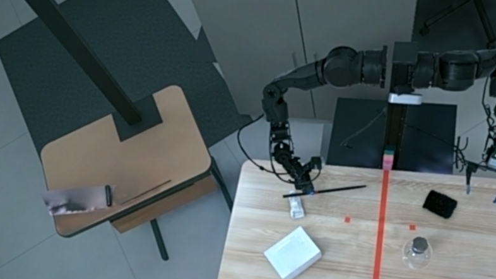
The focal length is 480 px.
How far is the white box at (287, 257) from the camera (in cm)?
159.7
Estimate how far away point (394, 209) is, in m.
1.653
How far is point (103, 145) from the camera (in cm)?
202.8
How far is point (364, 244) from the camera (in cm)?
162.7
